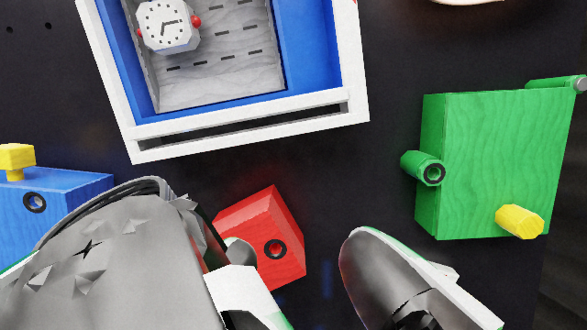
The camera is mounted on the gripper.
Input: I'm wondering how far the green box seen at <487, 189> is from the surface at <331, 257>.
Output: 5.4 inches
Input: I'm wondering how far the surface at <531, 304> is from the surface at <513, 53>.
Output: 9.5 inches
Input: I'm wondering how far the surface at <10, 7> is from the surface at <281, 254>.
Output: 10.6 inches
Input: I'm wondering how far the surface at <371, 49> is from the surface at <503, 43>.
Output: 3.9 inches
Input: In terms of distance from the camera, does the surface at <281, 254> exceed the surface at <331, 257>? (Y/N)
Output: N
Input: What's nearer the camera in this picture, the surface at <531, 304> or the green box seen at <487, 189>?
Output: The green box seen at <487, 189>
Input: is the surface at <503, 43> further away than 14 inches from cam
(Y/N)
Output: N
Input: Give me the range from the camera to the surface at <10, 7>.
Output: 7.0 inches
